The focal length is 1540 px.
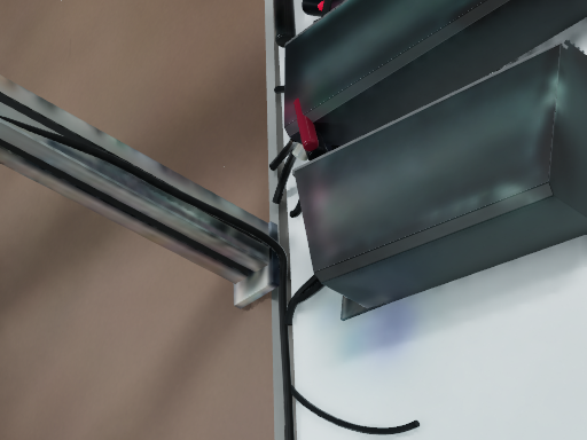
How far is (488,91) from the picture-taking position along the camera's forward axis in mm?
1026

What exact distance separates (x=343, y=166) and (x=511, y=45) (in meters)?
0.148

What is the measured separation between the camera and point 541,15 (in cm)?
107.1

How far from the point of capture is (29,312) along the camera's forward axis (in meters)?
1.462

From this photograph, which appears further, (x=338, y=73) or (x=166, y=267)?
(x=166, y=267)

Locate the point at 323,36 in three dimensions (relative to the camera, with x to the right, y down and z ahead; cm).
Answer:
(2.4, -14.2, 119.5)

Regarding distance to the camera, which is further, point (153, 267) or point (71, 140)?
point (153, 267)

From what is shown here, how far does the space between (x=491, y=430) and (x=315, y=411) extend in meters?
0.165

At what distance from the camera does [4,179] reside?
161.5cm

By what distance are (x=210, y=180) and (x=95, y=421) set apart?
22.6cm

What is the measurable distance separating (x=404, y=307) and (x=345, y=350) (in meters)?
0.058

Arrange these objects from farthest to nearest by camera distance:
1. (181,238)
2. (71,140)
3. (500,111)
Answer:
(181,238), (71,140), (500,111)

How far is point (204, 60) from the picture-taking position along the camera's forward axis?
4.644ft

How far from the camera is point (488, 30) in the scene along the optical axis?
3.554 ft

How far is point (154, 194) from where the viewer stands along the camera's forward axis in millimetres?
1136

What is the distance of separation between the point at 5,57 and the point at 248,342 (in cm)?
67.5

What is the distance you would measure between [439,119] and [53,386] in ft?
1.643

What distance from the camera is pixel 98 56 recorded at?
1.573 metres

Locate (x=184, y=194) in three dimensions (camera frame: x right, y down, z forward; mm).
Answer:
(-82, -19, 1150)

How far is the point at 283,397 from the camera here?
3.721 ft

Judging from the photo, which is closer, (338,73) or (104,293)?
(338,73)

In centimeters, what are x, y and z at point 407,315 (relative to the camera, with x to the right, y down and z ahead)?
(8.0, 6.7, 108.2)

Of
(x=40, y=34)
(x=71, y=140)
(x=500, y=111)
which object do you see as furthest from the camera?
(x=40, y=34)
